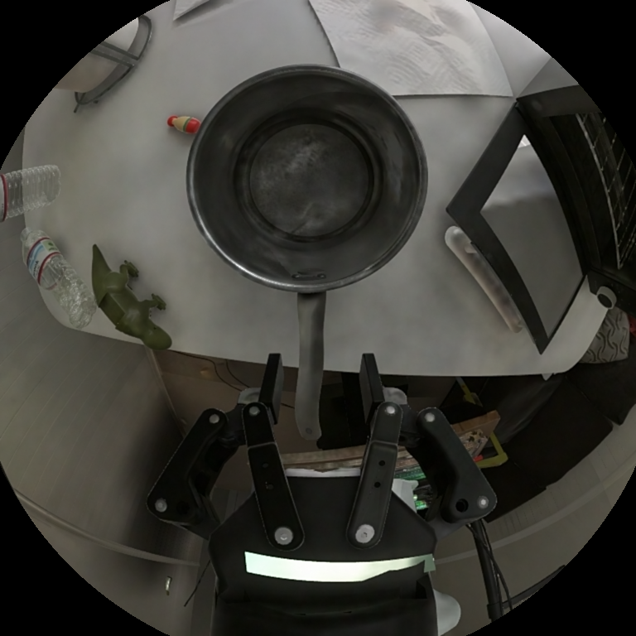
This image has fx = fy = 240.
Prompt: Let me know the depth of pixel [323, 320]. In cm, please.
Response: Approx. 18 cm

Prompt: Let me know the depth of the sauce pot @ [320, 142]. In cm, please.
Response: Approx. 17 cm

Prompt: Let me know the depth of pixel [460, 406]. In cm, please.
Response: Approx. 48 cm

Prompt: Let me know the depth of the green dinosaur @ [127, 317]. In cm, please.
Response: Approx. 20 cm

Prompt: Let me know the depth of the crumpled bottle @ [51, 272]. In cm, please.
Response: Approx. 18 cm

